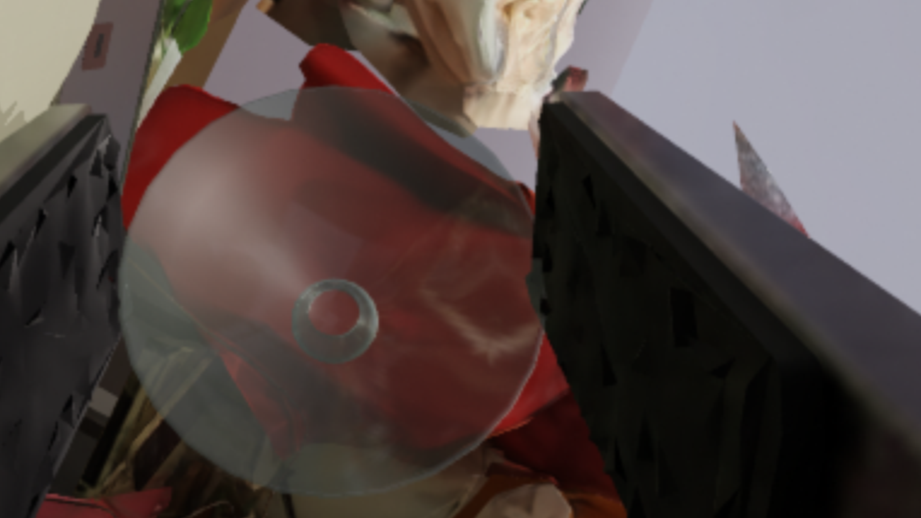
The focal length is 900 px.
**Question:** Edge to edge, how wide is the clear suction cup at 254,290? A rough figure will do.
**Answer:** 4 cm

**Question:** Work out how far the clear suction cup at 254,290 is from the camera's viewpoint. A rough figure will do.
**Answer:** 10 cm

